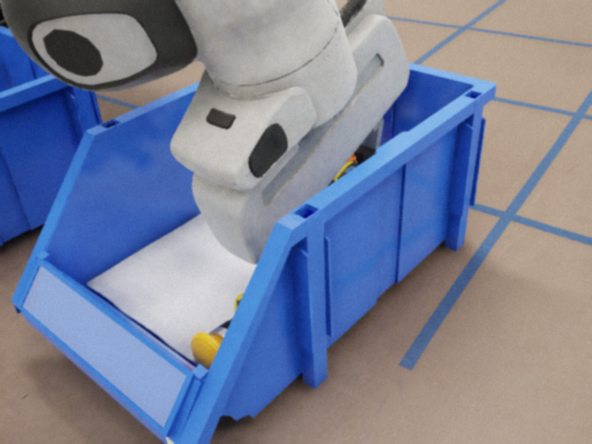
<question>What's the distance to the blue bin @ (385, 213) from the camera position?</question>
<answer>~42.8 cm</answer>
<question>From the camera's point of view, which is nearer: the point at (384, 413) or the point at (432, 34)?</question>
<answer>the point at (384, 413)</answer>
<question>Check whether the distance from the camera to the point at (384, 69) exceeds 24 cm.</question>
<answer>yes</answer>
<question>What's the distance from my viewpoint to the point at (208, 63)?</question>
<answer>~35.3 cm</answer>
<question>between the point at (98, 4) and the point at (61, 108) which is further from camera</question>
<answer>the point at (61, 108)</answer>
